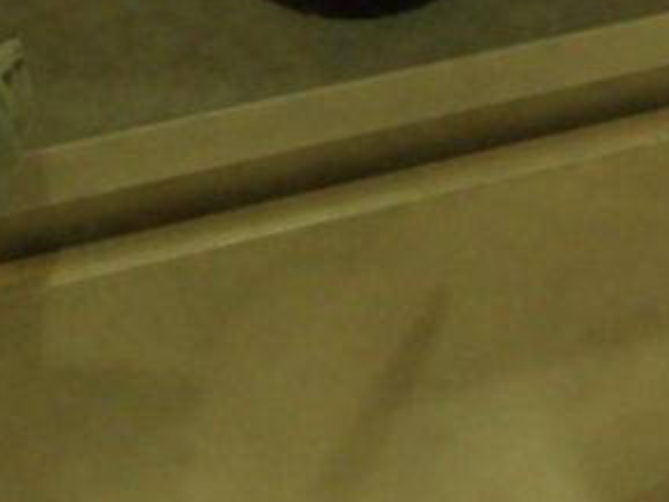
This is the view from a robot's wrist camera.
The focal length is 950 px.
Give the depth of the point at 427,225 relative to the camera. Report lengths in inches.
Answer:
About 9.4 in
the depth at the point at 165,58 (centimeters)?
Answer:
About 18.6 cm
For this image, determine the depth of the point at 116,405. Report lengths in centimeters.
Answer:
About 27.6 cm
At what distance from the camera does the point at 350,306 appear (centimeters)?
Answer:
About 26.5 cm
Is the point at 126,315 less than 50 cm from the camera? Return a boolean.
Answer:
True
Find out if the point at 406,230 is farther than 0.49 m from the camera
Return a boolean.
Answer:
False
